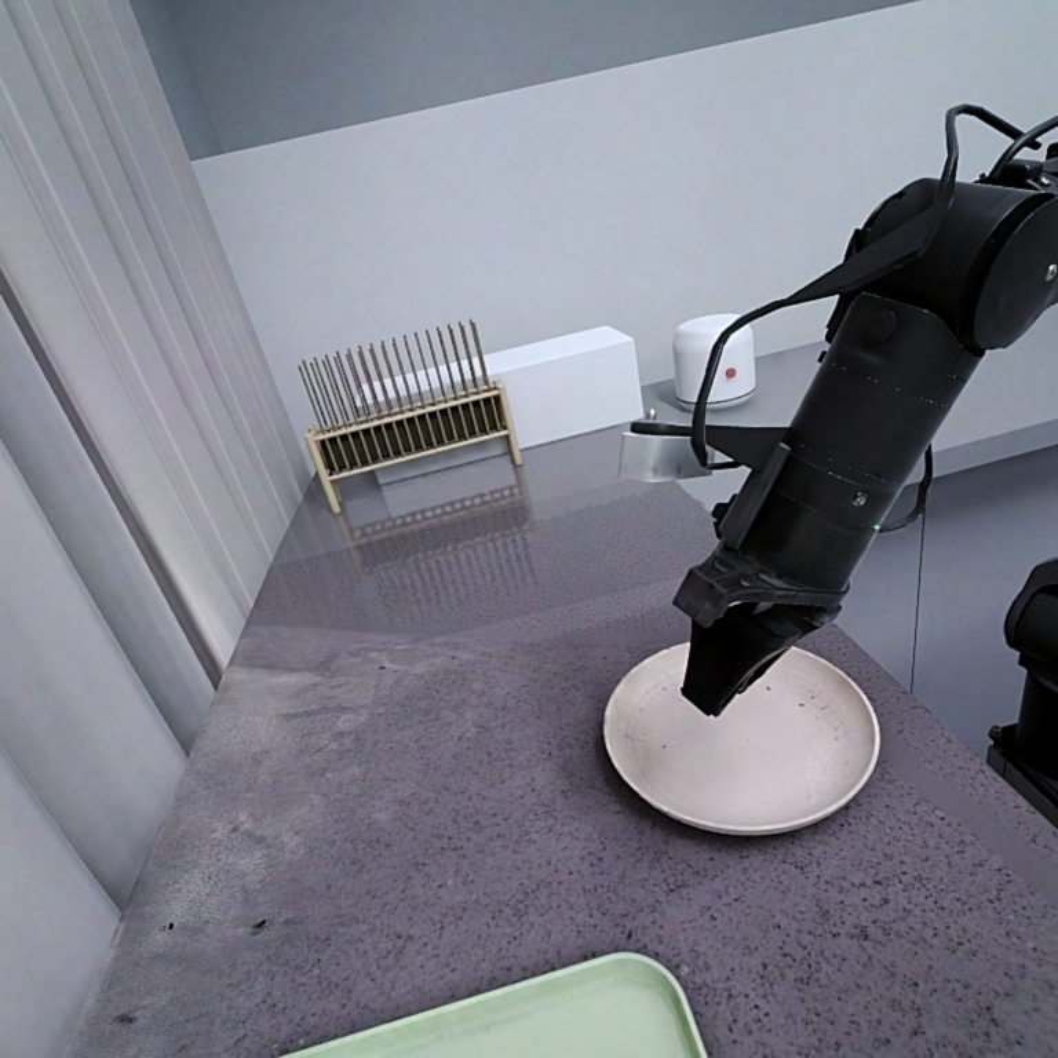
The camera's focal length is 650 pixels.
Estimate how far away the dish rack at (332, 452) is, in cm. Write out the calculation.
True size ≈ 34.2 cm
Edge pixels: (305, 440), (505, 387)
Size in the image = √((505 − 305)² + (440 − 387)²) = 207 px
Distance from the camera = focal length × true size / size in the image = 650 × 34.2 / 207 = 107.4 cm
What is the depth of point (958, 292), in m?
0.244
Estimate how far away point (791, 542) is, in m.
0.294
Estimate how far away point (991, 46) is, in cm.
127.2
